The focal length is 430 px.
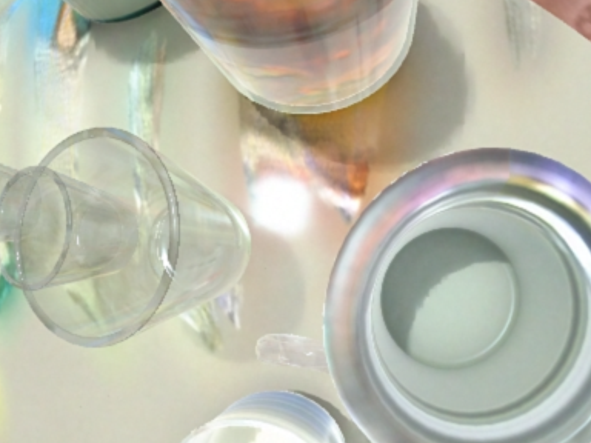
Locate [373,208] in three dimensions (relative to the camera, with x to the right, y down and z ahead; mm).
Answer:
(16, -3, 86)

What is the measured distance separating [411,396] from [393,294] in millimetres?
53

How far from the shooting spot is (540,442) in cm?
7.6

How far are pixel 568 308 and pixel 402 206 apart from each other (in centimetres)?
6.1

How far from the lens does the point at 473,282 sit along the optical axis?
0.478ft

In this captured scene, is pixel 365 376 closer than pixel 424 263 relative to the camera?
Yes

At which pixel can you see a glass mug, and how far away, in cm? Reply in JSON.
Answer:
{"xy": [290, 345], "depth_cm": 11.1}

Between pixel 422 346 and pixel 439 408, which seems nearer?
pixel 439 408

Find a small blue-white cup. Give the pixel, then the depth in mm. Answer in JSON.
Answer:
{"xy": [260, 437], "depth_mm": 174}

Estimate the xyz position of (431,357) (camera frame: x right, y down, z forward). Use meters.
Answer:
(0.049, 0.049, 0.146)

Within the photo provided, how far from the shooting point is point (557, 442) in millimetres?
74

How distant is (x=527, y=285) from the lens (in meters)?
0.132

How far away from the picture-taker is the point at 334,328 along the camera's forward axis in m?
0.085

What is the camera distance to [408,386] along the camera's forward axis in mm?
108

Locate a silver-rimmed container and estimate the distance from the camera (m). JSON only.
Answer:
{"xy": [462, 308], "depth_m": 0.146}

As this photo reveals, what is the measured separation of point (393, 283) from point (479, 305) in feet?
0.108

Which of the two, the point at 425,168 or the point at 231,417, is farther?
the point at 231,417

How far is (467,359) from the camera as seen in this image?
0.471 ft

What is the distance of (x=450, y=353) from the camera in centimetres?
14.5

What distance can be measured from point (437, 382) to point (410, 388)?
0.079 ft
